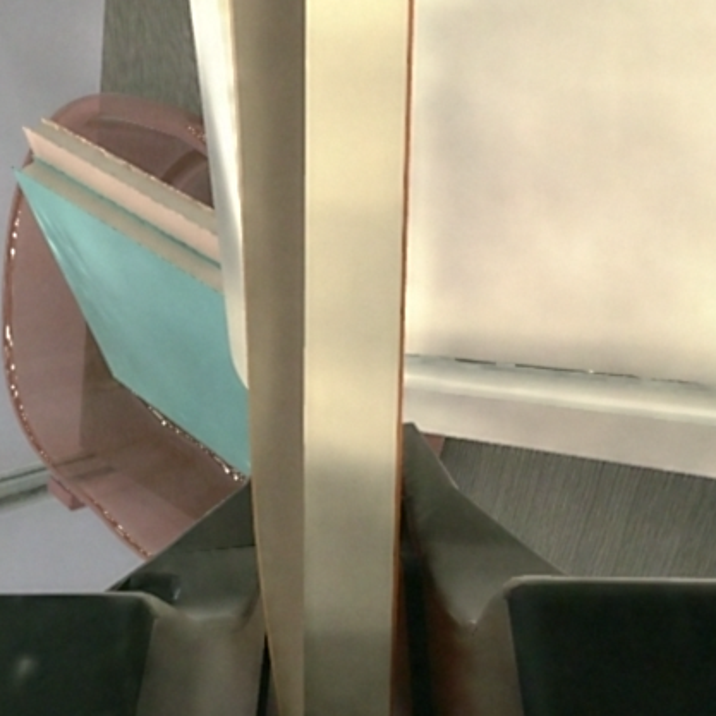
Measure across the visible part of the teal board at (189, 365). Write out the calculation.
Physical size ≈ 25.0 cm
Endpoints: (107, 197), (243, 473)
Size in pixels = √((243 - 107)² + (473 - 197)²) = 308 px
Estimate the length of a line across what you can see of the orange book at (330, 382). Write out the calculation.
Physical size ≈ 1.1 cm
Endpoints: (247, 382), (403, 382)
Size in pixels = 403 - 247 = 156 px
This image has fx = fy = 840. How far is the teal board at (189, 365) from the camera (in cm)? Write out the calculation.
Depth = focal length × physical size / size in pixels = 840 × 25.0 / 308 = 68.2 cm
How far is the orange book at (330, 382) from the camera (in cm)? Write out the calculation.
Depth = focal length × physical size / size in pixels = 840 × 1.1 / 156 = 5.9 cm
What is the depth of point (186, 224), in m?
0.527
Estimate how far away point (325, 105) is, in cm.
5.7
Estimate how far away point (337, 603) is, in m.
0.064
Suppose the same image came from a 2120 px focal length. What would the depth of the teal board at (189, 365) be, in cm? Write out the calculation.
Depth = focal length × physical size / size in pixels = 2120 × 25.0 / 308 = 172.1 cm
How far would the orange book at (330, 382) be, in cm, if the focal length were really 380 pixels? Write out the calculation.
Depth = focal length × physical size / size in pixels = 380 × 1.1 / 156 = 2.7 cm
